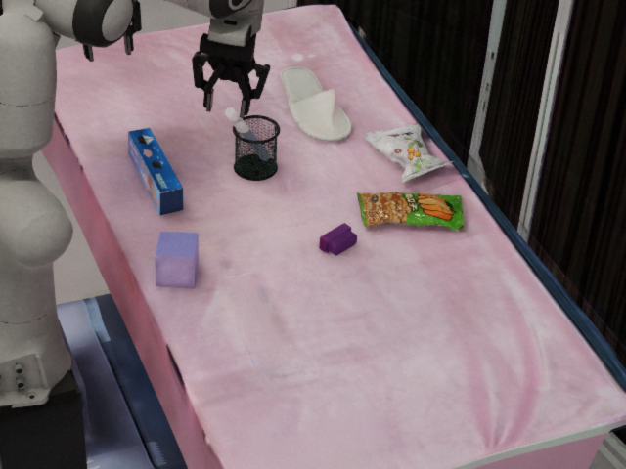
Quick one: depth of the purple block located at [341, 240]? Round it. 2.6 m
Tell me the distance from the viewpoint to the long clear cylinder located at [240, 123]. Round it. 2.7 m
At what distance from the camera does the black mesh holder located at [245, 166] appear? Round it. 2.8 m
The white slipper located at [328, 124] or the lavender-blue cube located at [172, 253], which one's closer? the lavender-blue cube
In this picture, how far from the camera is the blue box located at [154, 163]? Round it. 2.8 m
what depth is the surface at [413, 13] at
Round it. 3.5 m
How far does the white snack bag located at [396, 146] lie from the point of view of this shot? Round it. 2.9 m
